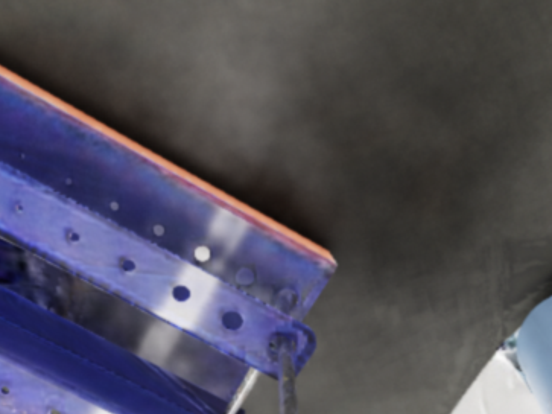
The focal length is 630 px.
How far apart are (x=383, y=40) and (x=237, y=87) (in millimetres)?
68

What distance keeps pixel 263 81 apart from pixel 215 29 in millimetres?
31

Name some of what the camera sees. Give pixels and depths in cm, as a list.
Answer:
- blue tool holder (53,302): 31.5 cm

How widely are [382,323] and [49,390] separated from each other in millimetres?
161

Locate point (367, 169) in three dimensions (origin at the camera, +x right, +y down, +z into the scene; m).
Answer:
(0.043, -0.017, 0.297)

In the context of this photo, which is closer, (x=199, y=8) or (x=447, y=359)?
(x=199, y=8)

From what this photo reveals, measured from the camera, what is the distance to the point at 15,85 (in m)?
0.261

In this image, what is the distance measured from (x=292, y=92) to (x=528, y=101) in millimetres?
107

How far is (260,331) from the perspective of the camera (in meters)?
0.229

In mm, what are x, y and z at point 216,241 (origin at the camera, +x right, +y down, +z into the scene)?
(-25, 15, 271)

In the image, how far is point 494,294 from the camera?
30.8 centimetres

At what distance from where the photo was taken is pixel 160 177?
0.266 metres

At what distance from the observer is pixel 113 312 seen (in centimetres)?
31.5

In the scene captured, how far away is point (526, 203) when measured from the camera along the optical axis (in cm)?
29.8

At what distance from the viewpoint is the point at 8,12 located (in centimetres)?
28.8

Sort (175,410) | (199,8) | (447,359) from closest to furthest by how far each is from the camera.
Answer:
1. (175,410)
2. (199,8)
3. (447,359)

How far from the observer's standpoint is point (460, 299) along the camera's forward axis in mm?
310
